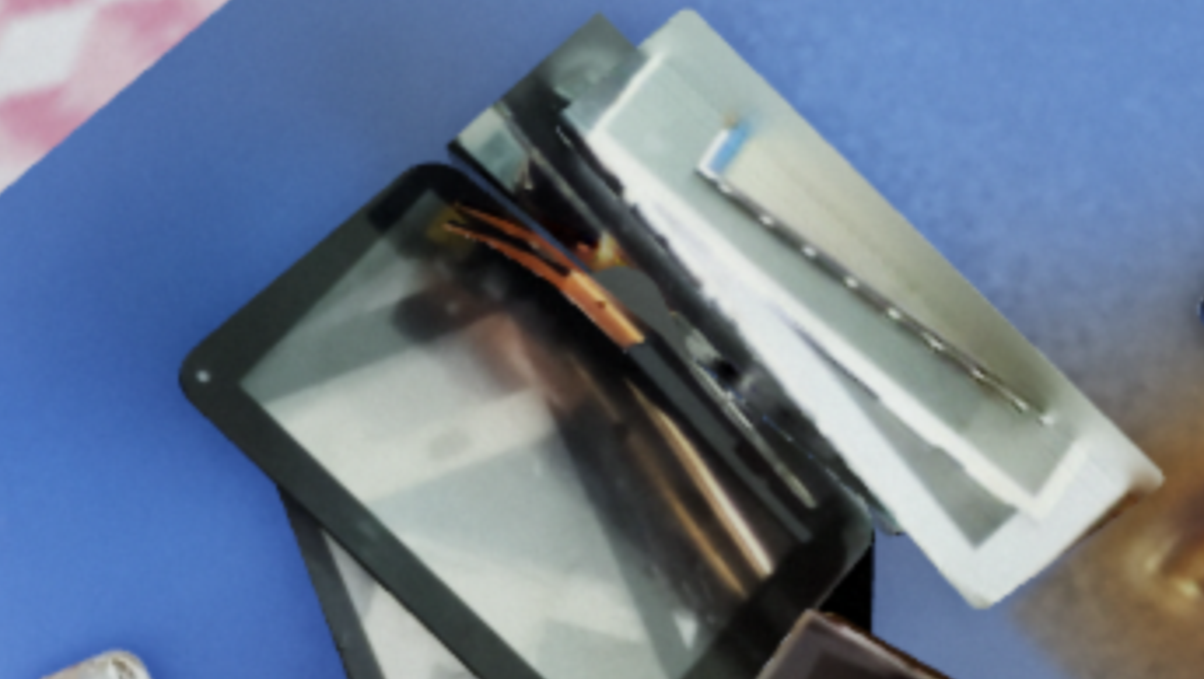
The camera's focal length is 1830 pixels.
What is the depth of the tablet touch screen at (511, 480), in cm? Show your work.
True span ≈ 11.5 cm
Endpoints: (396, 601), (653, 333)
Span in pixels = sqrt((653 - 396)^2 + (601 - 333)^2) = 371 px
Distance from the camera = focal length * true span / span in pixels = 1830 * 11.5 / 371 = 56.7 cm
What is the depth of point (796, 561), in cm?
56.9
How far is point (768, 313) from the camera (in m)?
0.578
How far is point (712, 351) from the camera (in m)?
0.583
